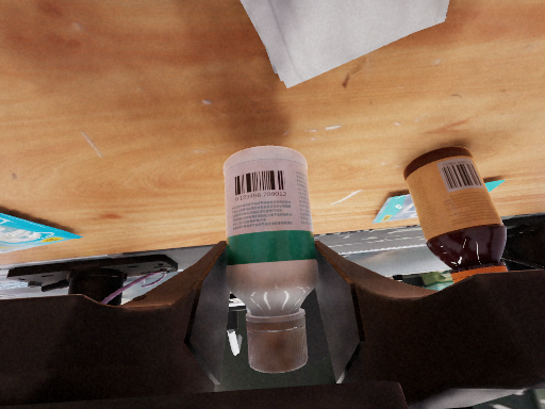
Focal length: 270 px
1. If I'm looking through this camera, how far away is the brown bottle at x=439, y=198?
Depth: 0.174 m.
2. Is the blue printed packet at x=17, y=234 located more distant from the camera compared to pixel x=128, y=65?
Yes.
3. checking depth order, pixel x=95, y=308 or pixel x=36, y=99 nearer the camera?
It looks like pixel x=95, y=308 is nearer.
